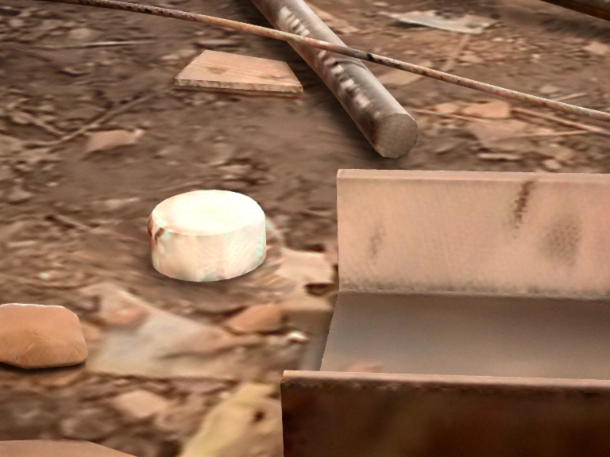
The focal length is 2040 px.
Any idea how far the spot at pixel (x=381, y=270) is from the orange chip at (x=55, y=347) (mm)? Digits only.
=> 94
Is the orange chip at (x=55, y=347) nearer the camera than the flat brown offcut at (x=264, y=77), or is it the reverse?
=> orange chip
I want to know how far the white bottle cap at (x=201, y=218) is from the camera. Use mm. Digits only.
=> 605
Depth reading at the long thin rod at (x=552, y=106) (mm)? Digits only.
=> 683
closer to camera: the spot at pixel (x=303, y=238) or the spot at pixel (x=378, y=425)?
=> spot at pixel (x=378, y=425)
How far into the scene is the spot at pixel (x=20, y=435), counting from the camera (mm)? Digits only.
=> 525
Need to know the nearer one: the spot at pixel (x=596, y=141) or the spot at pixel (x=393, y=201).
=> spot at pixel (x=393, y=201)
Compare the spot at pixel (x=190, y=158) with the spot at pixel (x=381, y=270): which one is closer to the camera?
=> spot at pixel (x=381, y=270)
